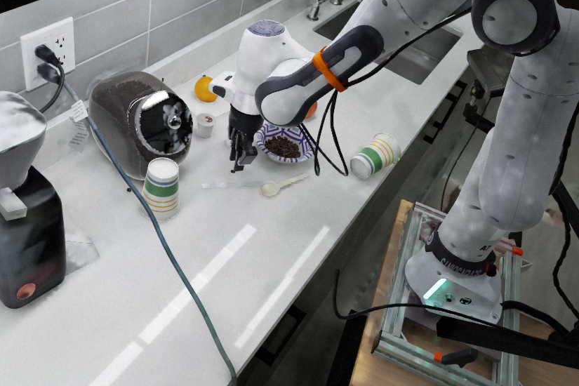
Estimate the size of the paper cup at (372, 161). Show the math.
Real span ≈ 13.2 cm
Opposite edges: (357, 177), (395, 139)
Apparent span = sqrt((395 - 357)^2 + (177 - 139)^2) = 54 px
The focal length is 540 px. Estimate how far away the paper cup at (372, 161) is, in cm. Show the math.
Distance from the camera = focal length * real span / apparent span = 540 * 13.2 / 54 = 132.0 cm
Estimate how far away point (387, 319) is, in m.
1.123
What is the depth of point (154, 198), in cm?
107.5
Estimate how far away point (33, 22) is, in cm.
93.5
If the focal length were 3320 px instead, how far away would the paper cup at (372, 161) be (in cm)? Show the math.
Distance from the camera = focal length * real span / apparent span = 3320 * 13.2 / 54 = 811.6 cm
